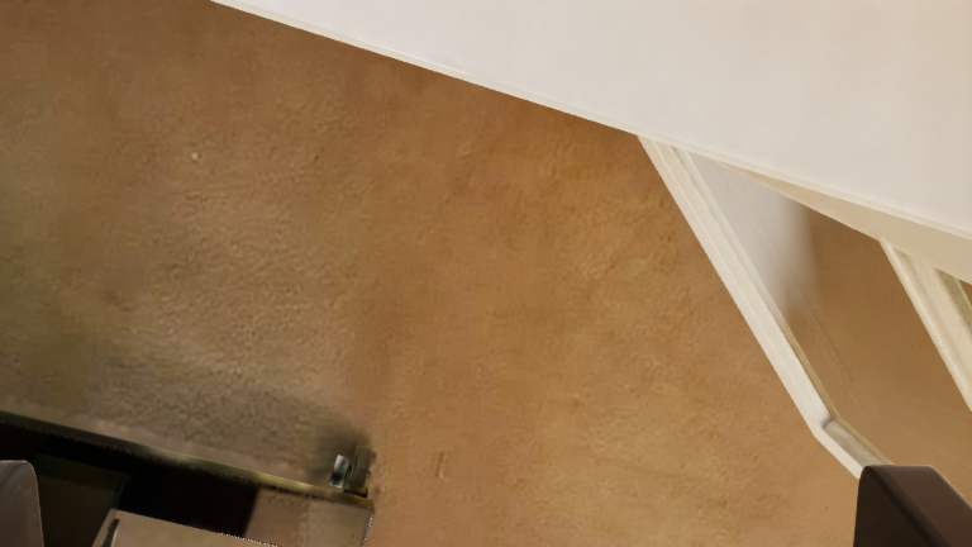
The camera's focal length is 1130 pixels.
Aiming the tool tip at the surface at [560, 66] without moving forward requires 18 mm to the right and 43 mm up.
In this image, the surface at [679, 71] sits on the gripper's right.
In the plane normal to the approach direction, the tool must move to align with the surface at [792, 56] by 64 mm to the right and 45 mm up.
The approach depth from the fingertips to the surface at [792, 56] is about 104 mm.
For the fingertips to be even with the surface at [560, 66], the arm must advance 99 mm.
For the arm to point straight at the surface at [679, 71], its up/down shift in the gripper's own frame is 42 mm up.
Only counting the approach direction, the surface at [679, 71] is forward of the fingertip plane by 101 mm.
